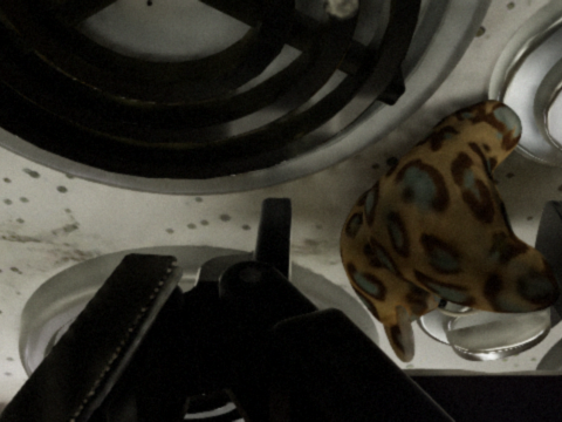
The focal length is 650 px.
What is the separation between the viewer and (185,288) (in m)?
0.201

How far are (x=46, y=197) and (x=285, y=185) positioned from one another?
6.8 cm

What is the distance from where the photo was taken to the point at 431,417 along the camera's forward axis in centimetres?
8.0

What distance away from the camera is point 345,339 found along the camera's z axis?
0.095 metres

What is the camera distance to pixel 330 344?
0.315ft

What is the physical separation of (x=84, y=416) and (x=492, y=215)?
0.089 metres

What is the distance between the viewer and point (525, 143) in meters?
0.160

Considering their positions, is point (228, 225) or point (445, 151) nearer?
point (445, 151)

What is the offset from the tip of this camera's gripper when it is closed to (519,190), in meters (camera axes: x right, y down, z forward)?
(0.033, -0.008, 0.010)

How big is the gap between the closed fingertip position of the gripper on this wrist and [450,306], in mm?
55

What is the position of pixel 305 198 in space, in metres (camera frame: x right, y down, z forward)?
(0.007, -0.004, 0.185)

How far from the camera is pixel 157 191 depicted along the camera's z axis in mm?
167

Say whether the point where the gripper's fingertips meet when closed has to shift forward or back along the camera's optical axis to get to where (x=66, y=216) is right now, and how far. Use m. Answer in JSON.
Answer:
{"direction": "forward", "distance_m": 0.021}

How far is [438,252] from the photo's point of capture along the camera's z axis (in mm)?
135

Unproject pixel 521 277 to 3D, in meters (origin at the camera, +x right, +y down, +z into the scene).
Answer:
(0.049, 0.014, 0.131)

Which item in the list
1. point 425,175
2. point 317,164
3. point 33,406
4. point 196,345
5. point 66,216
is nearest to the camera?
point 33,406

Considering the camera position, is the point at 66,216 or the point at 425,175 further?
the point at 66,216

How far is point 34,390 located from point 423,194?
0.084 m

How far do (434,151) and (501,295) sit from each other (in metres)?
0.034

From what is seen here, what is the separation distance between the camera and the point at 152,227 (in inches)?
7.71

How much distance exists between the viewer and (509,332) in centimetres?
20.8

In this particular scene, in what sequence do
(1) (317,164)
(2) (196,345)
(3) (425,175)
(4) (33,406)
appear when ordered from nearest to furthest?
(4) (33,406) < (2) (196,345) < (3) (425,175) < (1) (317,164)

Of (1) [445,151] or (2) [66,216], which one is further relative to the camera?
(2) [66,216]

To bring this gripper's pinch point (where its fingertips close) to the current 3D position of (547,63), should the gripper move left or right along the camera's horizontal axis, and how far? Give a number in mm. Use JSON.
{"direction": "right", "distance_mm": 24}

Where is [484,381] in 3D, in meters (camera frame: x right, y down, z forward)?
(0.031, 0.026, 0.097)

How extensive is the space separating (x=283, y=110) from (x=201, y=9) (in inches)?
1.04

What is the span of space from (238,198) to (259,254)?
5.4 centimetres
